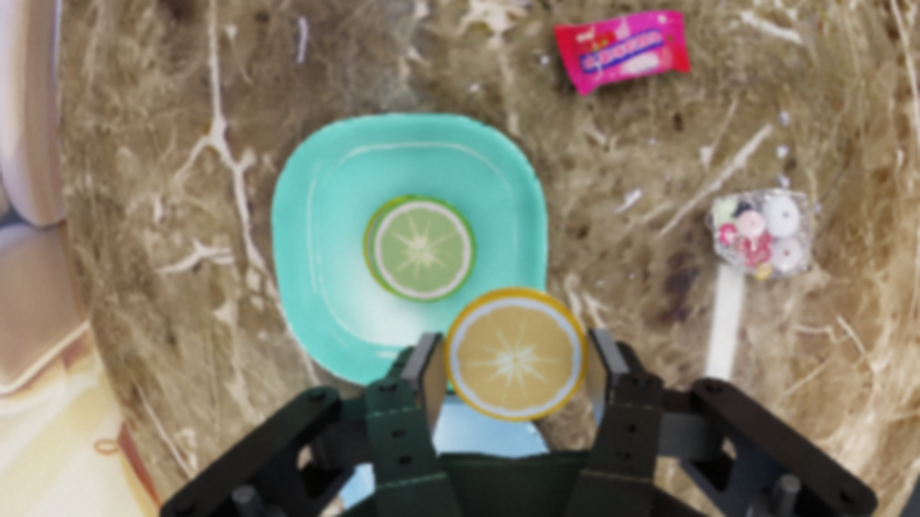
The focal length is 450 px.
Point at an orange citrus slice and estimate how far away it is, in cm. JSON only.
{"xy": [522, 358], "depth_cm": 15.4}
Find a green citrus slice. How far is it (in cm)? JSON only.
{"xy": [431, 234], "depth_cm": 19.9}
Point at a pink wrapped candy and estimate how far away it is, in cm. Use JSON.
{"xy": [617, 61], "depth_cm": 18.0}
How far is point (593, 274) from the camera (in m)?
0.226
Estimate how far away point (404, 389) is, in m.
0.110
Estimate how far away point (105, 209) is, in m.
0.214
